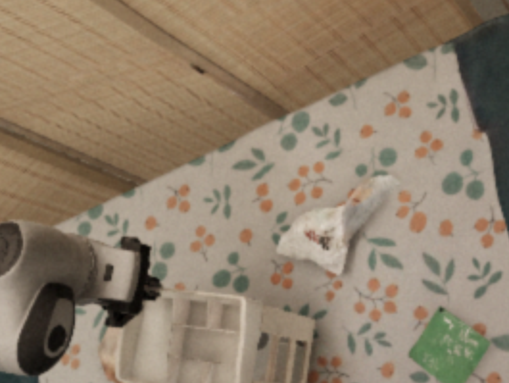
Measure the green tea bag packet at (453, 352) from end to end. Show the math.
Actual span ≈ 9.7 cm
Edges: (422, 332), (476, 367)
Span in pixels = √((476 - 422)² + (367 - 332)²) = 64 px
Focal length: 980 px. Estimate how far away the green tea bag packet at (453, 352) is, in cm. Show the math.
Depth = focal length × actual span / span in pixels = 980 × 9.7 / 64 = 148.5 cm
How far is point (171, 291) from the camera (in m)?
1.418
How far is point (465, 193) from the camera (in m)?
1.545
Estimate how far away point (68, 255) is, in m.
1.198
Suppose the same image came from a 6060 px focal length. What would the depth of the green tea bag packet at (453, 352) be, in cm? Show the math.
Depth = focal length × actual span / span in pixels = 6060 × 9.7 / 64 = 918.5 cm
